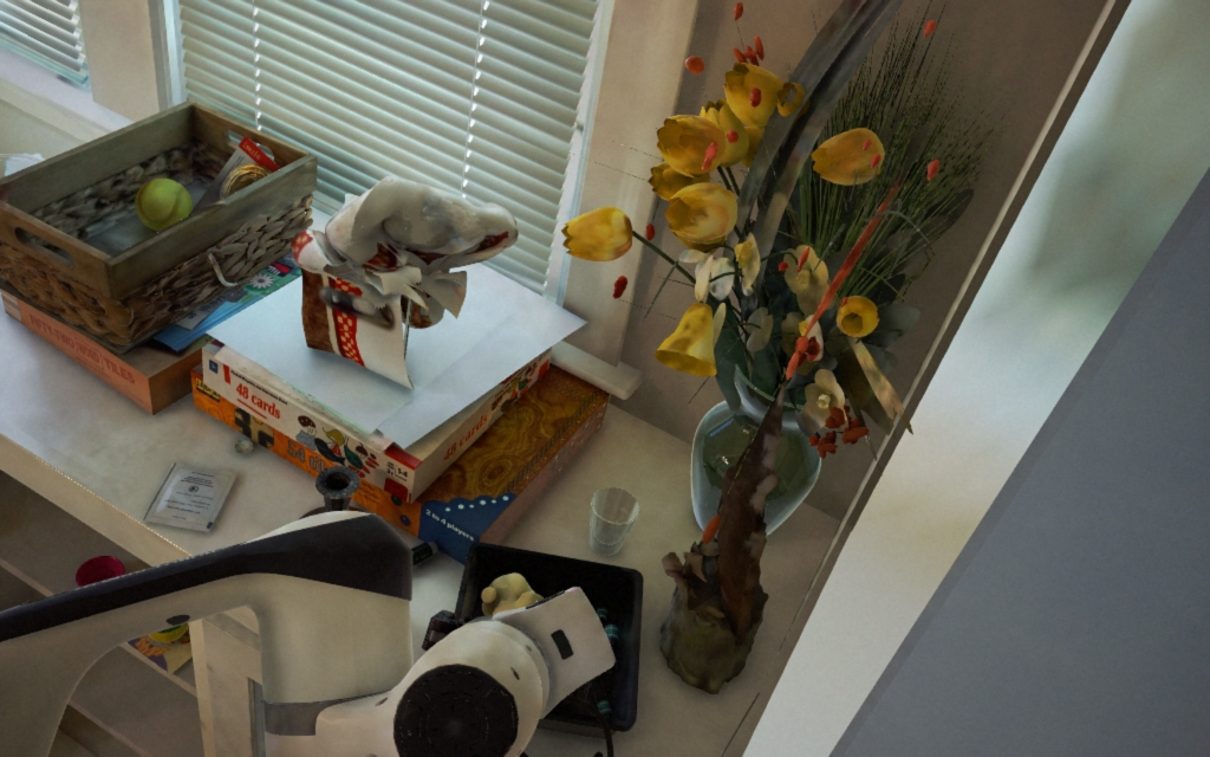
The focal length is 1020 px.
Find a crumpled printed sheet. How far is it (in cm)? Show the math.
Pixel: (384, 252)
Endpoints: (327, 351), (438, 189)
Apparent size = √((438 − 327)² + (351 − 189)²) = 196 px
True size ≈ 19.7 cm
Depth = focal length × true size ÷ apparent size = 1020 × 19.7 ÷ 196 = 102.5 cm
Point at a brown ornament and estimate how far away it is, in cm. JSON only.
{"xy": [715, 635], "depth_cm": 92.9}
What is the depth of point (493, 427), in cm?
110.1
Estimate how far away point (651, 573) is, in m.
1.061
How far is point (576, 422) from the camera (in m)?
1.131
